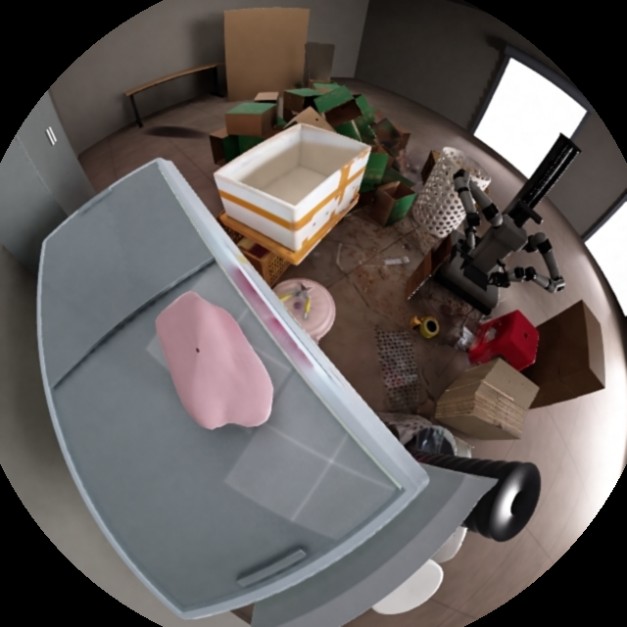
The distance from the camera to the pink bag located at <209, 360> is 0.316 m.
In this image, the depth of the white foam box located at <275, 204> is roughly 0.756 m.
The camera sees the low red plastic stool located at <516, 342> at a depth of 0.939 m.
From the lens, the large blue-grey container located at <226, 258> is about 0.497 m away.
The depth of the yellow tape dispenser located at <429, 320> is 1.273 m.
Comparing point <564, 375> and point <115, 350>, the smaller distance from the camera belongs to point <115, 350>.
